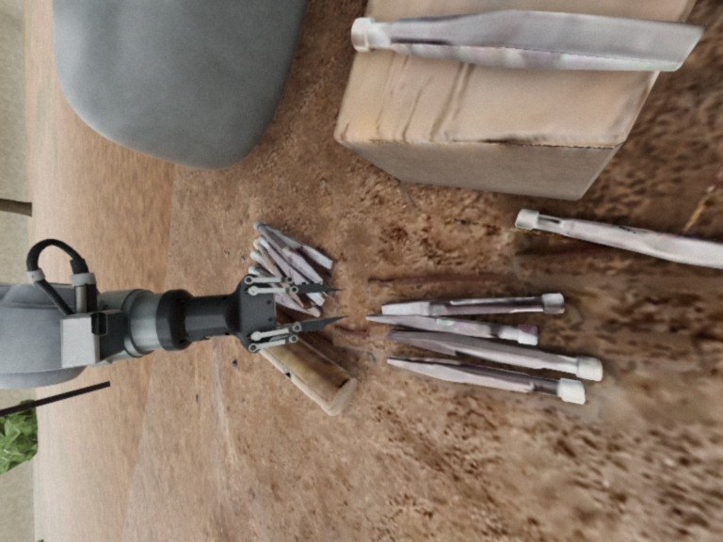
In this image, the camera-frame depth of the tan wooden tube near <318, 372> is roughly 37.8 cm.
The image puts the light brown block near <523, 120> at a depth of 15.3 cm.
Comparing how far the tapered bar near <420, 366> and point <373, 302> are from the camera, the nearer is the tapered bar near <420, 366>.
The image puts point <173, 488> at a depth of 109.7 cm.
